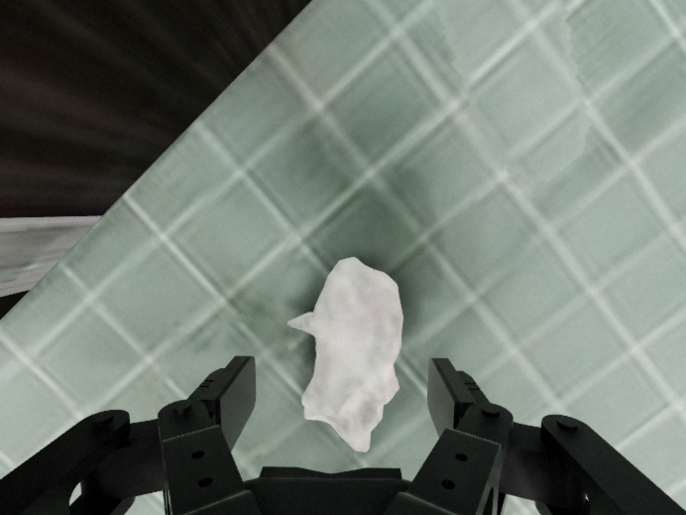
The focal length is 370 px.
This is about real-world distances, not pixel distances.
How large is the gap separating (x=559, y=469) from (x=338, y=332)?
0.089 meters

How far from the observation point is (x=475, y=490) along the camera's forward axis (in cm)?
6.6

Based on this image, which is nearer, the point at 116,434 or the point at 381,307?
the point at 116,434

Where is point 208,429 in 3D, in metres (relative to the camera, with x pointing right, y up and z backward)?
(-0.031, -0.041, -0.086)

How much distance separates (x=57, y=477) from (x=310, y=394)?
100 mm

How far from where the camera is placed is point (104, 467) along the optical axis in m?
0.094

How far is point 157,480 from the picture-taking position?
0.321 feet

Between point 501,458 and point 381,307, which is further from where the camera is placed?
point 381,307

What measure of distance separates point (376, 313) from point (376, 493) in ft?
0.276

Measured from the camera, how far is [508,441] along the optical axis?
9.1 cm

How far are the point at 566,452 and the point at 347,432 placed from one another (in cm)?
9.2

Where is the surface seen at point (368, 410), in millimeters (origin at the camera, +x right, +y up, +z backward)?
(11, -69, -161)

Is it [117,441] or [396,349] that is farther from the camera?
[396,349]

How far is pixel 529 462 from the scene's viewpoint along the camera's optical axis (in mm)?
92

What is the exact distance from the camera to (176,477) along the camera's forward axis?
70 mm

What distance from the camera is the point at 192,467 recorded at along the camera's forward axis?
0.073 meters

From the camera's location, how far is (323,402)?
0.158 m
